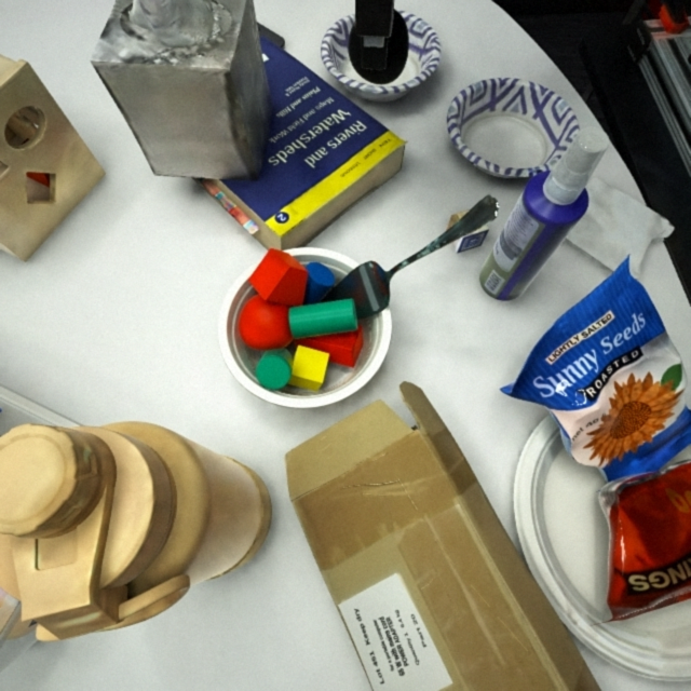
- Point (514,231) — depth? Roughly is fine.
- approximately 15 inches
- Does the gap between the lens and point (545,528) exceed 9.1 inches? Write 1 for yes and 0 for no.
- 1
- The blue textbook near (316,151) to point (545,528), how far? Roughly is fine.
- approximately 17 inches
